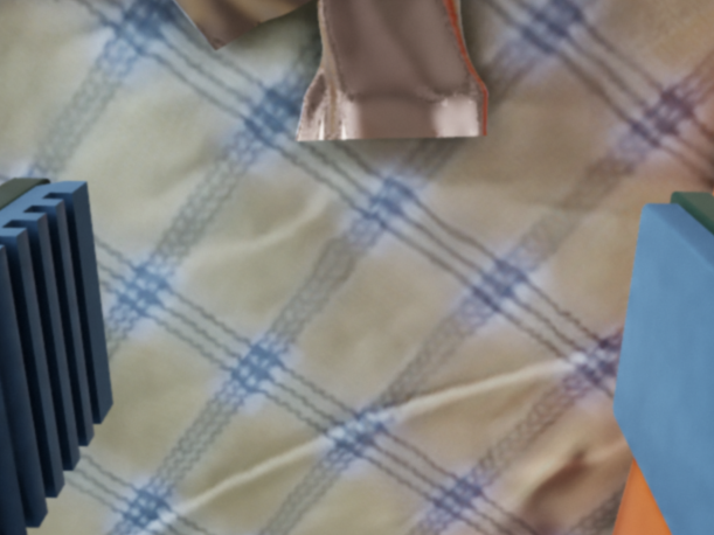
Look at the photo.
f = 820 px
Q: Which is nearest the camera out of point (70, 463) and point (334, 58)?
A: Point (70, 463)
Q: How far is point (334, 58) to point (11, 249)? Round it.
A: 4 inches
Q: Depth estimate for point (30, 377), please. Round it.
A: 3 inches
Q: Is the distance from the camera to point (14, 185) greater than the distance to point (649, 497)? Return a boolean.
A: False
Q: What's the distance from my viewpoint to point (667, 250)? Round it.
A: 3 inches
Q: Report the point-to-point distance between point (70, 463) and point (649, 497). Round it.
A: 5 inches
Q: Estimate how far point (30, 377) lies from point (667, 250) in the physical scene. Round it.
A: 2 inches
